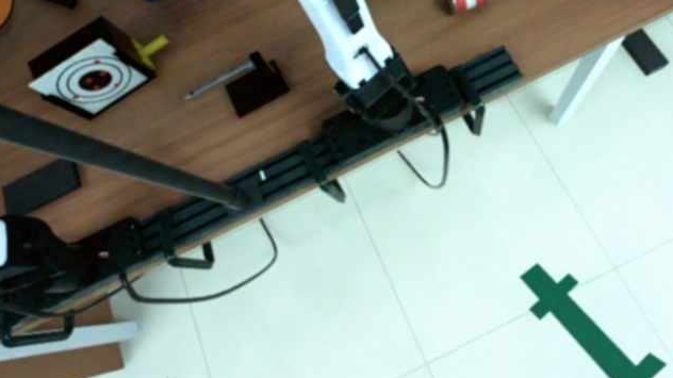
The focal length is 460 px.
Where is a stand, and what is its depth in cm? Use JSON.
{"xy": [252, 93], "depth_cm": 73.9}
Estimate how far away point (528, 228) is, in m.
1.37
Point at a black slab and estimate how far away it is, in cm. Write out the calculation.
Location: (30, 192)
Edge pixels: (5, 205), (77, 169)
Size in pixels = sqrt((77 - 5)**2 + (205 - 169)**2) = 80 px
Actual size ~ 12.4 cm
Distance from the camera = focal length * actual size / size in pixels = 460 * 12.4 / 80 = 71.3 cm
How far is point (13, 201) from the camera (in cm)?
72.8
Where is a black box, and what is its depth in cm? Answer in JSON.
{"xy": [55, 59], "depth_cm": 70.4}
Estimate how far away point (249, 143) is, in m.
0.72
